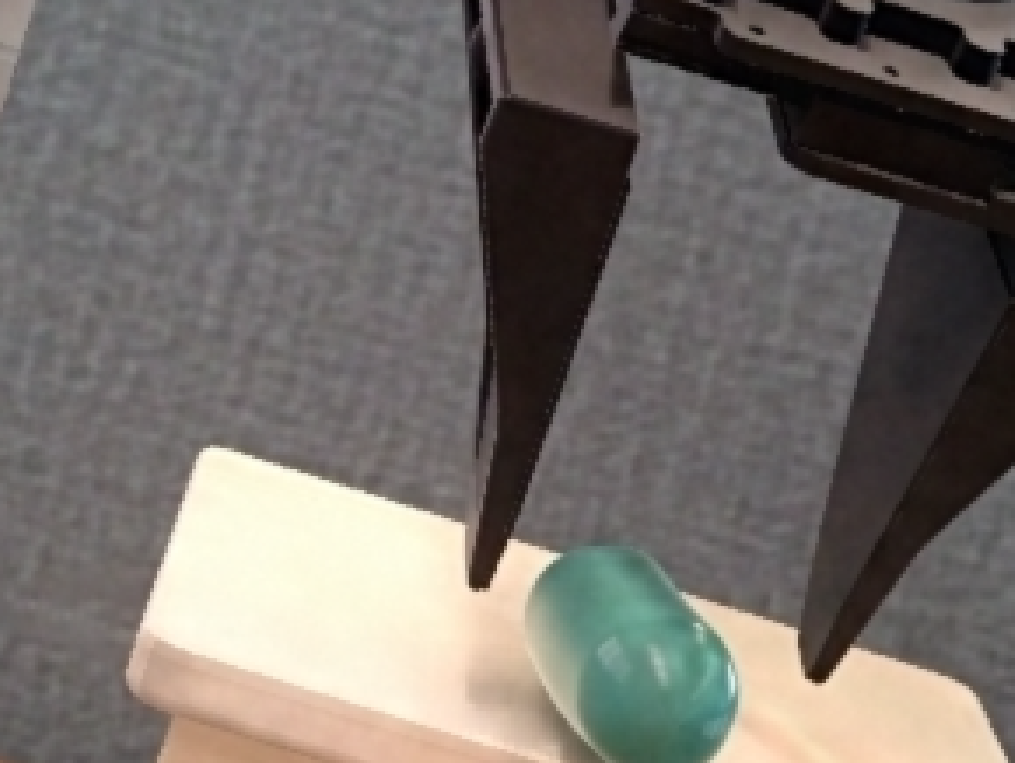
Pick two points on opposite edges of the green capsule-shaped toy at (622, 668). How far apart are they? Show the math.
True size: about 2.4 cm
Edge pixels: (567, 717), (692, 608)
Apparent size = sqrt((692 - 567)^2 + (717 - 608)^2) = 166 px
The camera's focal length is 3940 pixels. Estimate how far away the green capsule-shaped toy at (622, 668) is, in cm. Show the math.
Distance = focal length * true size / apparent size = 3940 * 2.4 / 166 = 57.0 cm
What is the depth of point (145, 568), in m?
0.849
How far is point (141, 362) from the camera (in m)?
0.840
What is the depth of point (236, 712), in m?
0.574
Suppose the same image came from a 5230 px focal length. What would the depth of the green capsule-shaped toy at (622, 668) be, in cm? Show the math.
Distance = focal length * true size / apparent size = 5230 * 2.4 / 166 = 75.6 cm
